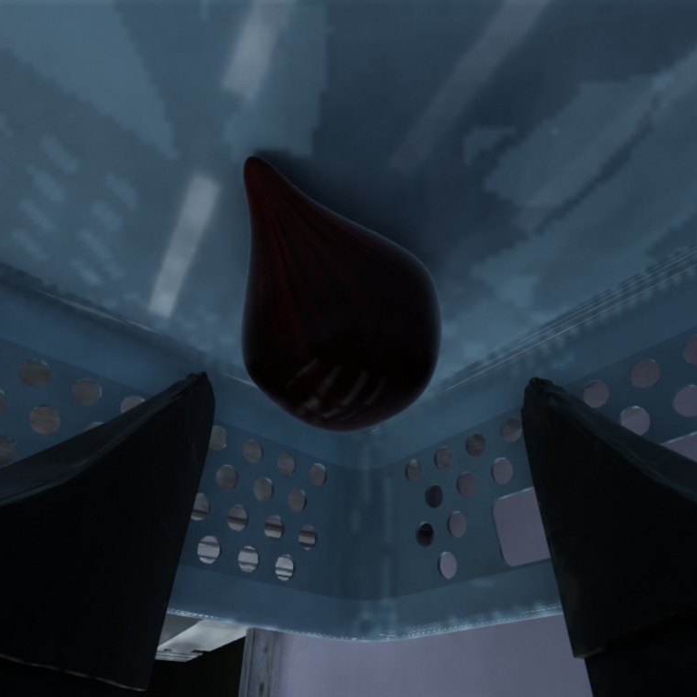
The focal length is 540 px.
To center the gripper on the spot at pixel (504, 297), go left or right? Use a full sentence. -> Relative to the gripper, the spot at pixel (504, 297) is on the right.
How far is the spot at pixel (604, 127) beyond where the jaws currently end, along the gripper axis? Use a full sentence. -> The axial distance from the jaws to the spot at pixel (604, 127) is 2.9 cm.
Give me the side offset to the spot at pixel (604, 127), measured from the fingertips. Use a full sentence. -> The side offset from the fingertips to the spot at pixel (604, 127) works out to 5.0 cm right.
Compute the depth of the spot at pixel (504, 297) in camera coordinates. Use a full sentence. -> The picture puts the spot at pixel (504, 297) at a depth of 15.6 cm.
